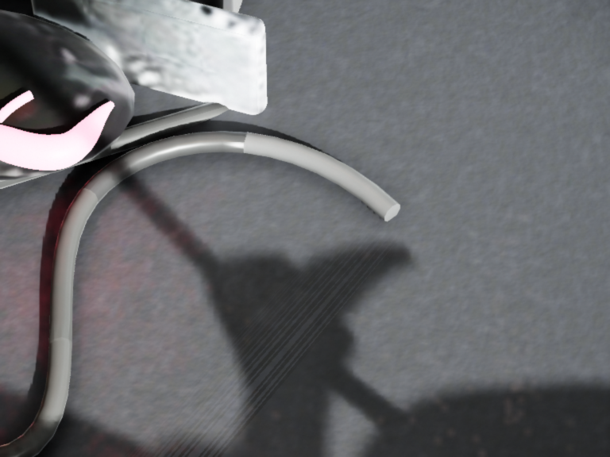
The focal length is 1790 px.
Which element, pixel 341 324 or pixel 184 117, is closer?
pixel 341 324

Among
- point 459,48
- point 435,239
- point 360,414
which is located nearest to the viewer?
point 360,414

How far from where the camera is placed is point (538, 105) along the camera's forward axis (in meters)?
0.438

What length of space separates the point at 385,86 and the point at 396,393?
0.296 ft

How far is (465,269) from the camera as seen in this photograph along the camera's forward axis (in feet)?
1.336

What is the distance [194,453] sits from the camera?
0.377 meters

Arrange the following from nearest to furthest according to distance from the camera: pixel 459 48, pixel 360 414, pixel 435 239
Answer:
pixel 360 414 < pixel 435 239 < pixel 459 48

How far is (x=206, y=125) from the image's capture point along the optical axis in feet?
1.424

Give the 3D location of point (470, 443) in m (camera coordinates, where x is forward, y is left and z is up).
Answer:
(0.379, -0.035, -0.045)

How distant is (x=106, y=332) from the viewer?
39.6 cm

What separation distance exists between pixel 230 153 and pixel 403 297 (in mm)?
58

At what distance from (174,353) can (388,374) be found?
0.047 metres

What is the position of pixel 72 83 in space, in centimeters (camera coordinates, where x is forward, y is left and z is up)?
(41.4, 5.4, 3.4)

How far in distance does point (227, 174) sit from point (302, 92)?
0.032 meters

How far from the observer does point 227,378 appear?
0.389 m

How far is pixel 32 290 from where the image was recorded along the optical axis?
1.323ft

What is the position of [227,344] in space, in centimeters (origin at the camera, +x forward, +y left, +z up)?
(39.4, 1.7, -2.6)

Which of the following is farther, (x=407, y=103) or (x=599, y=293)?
(x=407, y=103)

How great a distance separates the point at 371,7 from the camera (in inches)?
18.08

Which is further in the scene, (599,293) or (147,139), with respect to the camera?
(147,139)

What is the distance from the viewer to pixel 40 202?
0.419 m

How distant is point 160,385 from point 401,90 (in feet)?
0.337

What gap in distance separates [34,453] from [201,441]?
0.115 ft
